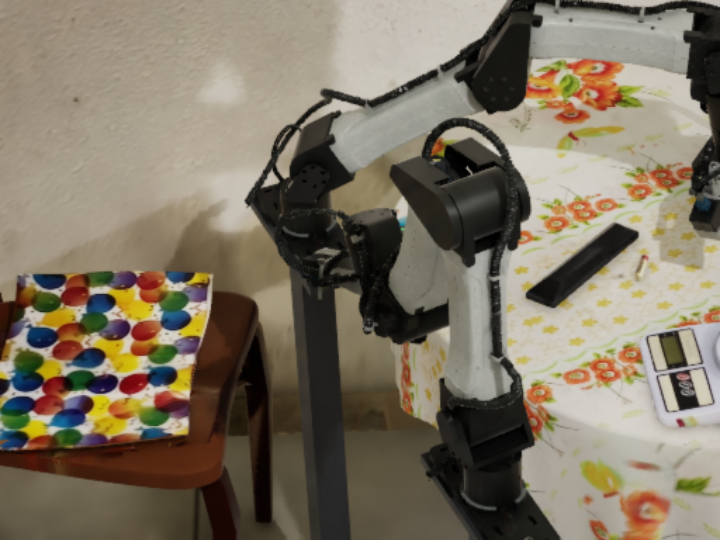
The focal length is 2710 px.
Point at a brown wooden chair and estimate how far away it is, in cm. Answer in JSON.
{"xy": [213, 390], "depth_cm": 351.8}
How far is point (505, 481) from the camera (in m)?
2.854
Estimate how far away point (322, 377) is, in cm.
342.6
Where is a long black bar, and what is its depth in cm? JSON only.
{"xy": [615, 241], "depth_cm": 325.1}
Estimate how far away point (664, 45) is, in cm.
303.5
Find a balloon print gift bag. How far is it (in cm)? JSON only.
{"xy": [92, 345], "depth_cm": 357.9}
